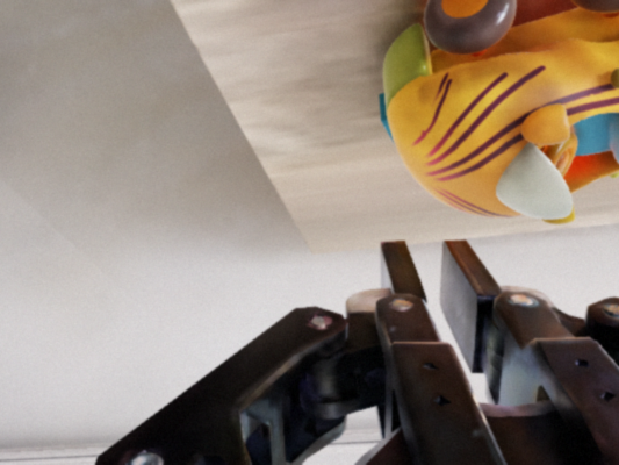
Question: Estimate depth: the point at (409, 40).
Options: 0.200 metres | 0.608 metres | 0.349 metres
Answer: 0.200 metres

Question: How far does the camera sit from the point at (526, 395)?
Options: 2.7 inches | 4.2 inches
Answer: 4.2 inches

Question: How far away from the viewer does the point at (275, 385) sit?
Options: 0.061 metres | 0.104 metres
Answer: 0.104 metres

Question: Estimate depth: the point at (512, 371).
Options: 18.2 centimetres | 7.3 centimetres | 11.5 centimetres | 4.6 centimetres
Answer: 11.5 centimetres

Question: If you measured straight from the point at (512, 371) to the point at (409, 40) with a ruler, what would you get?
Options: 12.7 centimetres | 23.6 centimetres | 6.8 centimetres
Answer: 12.7 centimetres

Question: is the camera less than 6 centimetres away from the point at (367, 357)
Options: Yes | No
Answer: No

